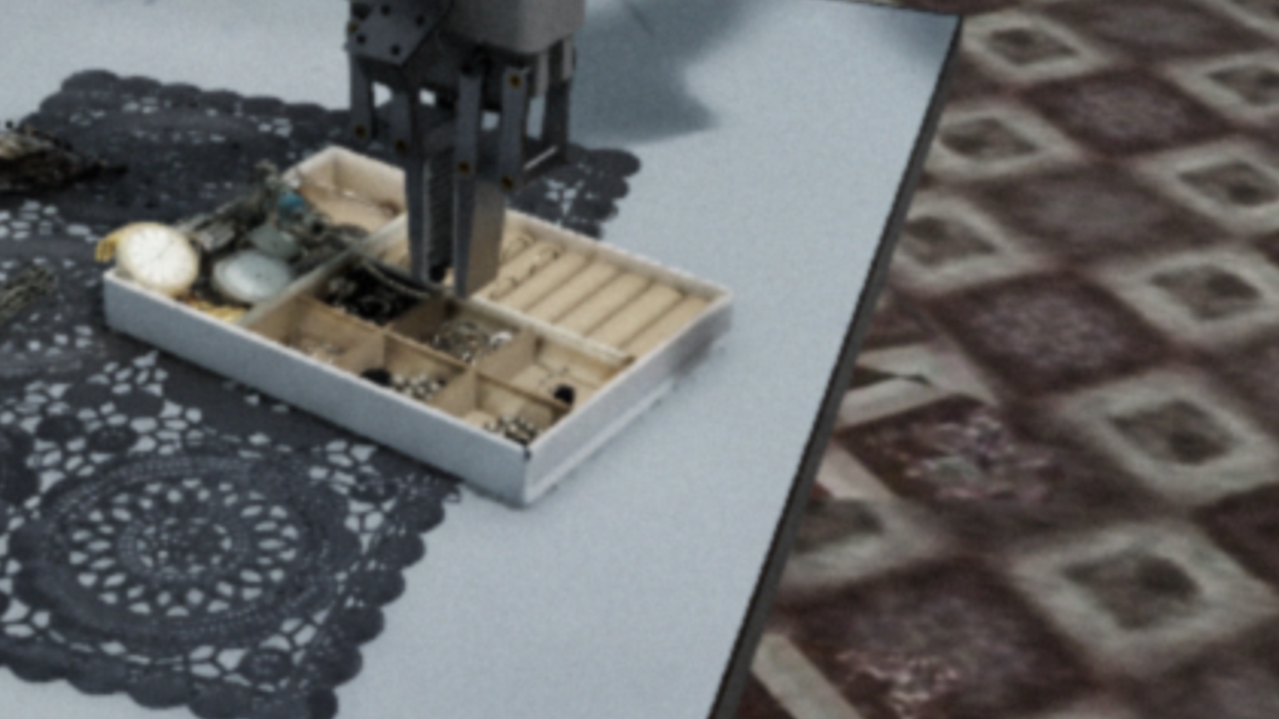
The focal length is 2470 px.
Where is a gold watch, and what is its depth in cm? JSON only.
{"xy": [150, 245], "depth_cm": 104.7}
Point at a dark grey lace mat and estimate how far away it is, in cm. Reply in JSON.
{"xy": [4, 479], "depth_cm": 95.3}
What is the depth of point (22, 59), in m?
1.291
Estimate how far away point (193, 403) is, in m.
1.005
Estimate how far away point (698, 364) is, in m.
1.037
